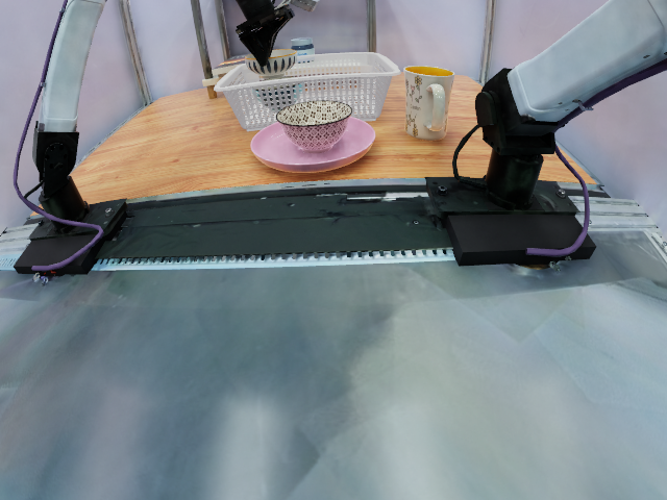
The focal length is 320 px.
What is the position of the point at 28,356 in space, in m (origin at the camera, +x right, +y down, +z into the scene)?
(-0.338, 0.118, 0.227)

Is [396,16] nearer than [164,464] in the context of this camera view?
No

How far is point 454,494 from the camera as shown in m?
0.156

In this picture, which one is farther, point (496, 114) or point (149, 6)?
point (149, 6)

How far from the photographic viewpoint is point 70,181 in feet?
1.112

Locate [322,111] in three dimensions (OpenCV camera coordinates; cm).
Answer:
(-1.8, -23.2, 50.6)

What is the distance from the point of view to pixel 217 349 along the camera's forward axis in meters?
0.247

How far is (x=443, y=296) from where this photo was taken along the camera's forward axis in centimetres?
27.7

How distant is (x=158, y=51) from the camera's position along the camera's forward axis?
0.862m

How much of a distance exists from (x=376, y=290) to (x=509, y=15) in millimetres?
950

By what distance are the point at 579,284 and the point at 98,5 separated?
66.8 cm

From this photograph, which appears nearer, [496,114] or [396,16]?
[496,114]

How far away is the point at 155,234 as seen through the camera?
0.357 meters

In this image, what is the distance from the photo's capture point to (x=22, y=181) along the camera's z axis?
0.475 m

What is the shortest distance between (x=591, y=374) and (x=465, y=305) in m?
0.137

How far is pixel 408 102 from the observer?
49.9cm

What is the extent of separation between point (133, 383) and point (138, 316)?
0.247 feet
